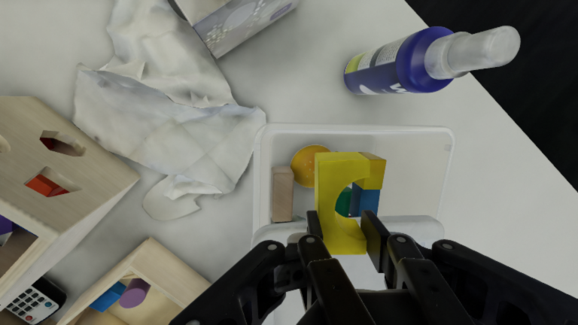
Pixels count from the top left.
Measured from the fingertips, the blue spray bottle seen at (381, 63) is 0.155m away.
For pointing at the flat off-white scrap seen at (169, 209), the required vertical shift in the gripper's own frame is down.
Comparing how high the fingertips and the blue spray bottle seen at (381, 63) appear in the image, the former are lower.
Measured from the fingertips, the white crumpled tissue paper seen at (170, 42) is 0.227m away.
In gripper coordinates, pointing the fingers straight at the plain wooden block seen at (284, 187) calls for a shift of 0.040m to the left and 0.021m down.
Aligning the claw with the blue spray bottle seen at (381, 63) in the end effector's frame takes 0.052m to the right and 0.117m up.
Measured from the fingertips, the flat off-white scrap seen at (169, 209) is 0.255m away.
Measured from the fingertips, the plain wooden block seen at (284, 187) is 0.147m away.
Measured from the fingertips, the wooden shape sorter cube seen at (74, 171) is 0.250m away.
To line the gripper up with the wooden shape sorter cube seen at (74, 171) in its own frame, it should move 0.239m to the left and 0.017m up.
